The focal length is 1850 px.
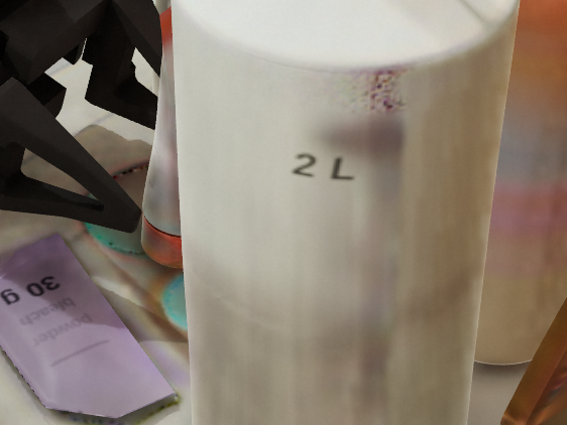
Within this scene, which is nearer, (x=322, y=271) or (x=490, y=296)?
(x=322, y=271)

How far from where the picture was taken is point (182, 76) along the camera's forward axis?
0.619 m

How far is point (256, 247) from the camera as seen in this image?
62.7cm

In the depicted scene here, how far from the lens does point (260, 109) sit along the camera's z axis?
1.940ft

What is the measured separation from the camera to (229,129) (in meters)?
0.605

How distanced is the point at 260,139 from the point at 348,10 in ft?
0.168

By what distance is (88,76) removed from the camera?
3.032ft

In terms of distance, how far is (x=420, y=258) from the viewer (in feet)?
2.068

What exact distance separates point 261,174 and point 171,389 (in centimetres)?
18.7

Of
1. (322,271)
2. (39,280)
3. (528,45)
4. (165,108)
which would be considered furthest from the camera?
(39,280)

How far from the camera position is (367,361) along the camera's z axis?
65.1cm

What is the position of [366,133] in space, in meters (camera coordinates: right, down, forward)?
(0.027, -0.025, 0.590)

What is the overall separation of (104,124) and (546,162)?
0.264 meters

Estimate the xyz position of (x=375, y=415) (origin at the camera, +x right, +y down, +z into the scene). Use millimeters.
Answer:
(33, 74, 669)

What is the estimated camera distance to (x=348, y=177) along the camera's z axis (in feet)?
1.970

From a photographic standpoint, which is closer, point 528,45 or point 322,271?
point 322,271

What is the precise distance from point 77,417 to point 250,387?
0.419 feet
